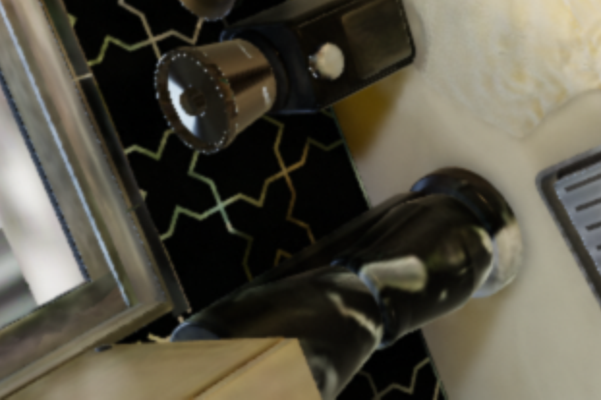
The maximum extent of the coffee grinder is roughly 0.30 m.
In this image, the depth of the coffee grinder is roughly 1.48 m.
